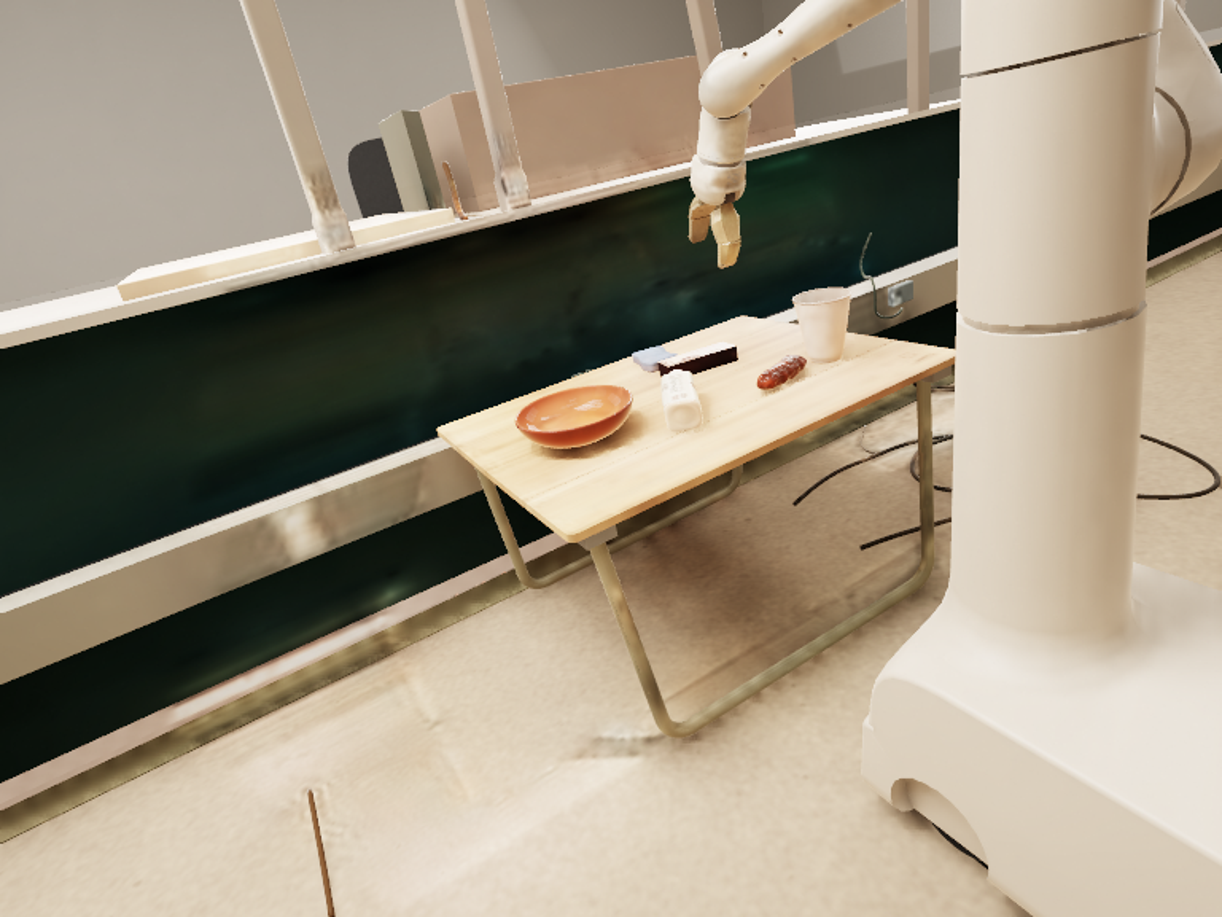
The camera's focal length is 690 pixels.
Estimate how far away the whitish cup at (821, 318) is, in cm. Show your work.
Real size ≈ 14.8 cm
Opposite edges: (821, 288), (821, 364)
Apparent size = 364 - 288 = 76 px
Depth = focal length · real size / apparent size = 690 · 14.8 / 76 = 134.4 cm
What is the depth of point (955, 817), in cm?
84.0
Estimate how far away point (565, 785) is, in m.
1.09
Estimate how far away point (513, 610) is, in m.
1.55
